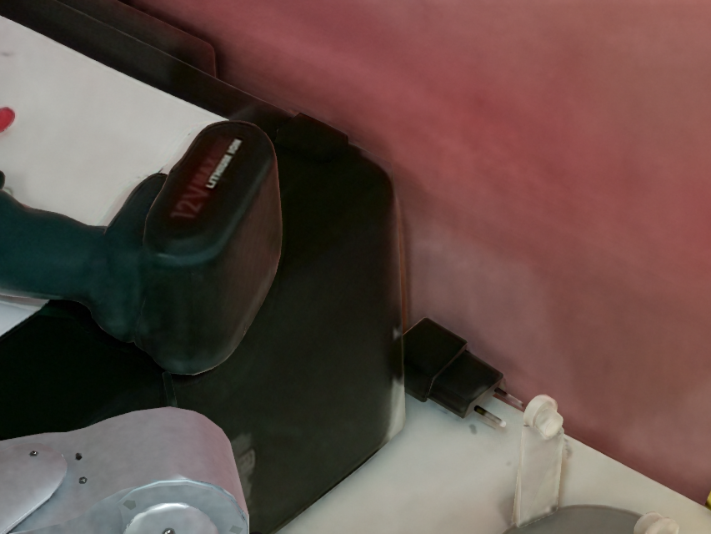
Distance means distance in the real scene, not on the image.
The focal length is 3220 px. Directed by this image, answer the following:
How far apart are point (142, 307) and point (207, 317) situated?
3.1 cm

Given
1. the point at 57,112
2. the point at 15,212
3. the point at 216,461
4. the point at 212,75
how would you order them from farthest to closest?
the point at 212,75, the point at 57,112, the point at 15,212, the point at 216,461

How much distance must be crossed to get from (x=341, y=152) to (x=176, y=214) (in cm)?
17.6

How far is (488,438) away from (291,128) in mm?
186

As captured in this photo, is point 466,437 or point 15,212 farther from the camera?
point 466,437

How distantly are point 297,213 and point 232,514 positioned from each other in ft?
1.146

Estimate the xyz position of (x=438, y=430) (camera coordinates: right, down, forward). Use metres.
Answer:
(0.041, 0.080, 1.581)

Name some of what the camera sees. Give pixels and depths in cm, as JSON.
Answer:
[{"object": "cordless drill", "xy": [182, 250], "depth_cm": 134.5}, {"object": "black power plug", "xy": [442, 350], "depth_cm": 158.7}]

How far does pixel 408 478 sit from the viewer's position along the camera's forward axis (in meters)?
1.554

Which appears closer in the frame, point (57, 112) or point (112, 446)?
point (112, 446)

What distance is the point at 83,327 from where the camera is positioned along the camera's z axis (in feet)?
4.650

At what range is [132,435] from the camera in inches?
45.71

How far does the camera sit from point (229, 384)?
4.733 feet

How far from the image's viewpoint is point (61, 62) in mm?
1539

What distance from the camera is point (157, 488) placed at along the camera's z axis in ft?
3.736

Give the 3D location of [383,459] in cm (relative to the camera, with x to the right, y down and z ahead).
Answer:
(1.4, 9.3, 156.5)

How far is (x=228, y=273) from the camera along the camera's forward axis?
1.360m

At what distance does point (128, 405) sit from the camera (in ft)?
4.536
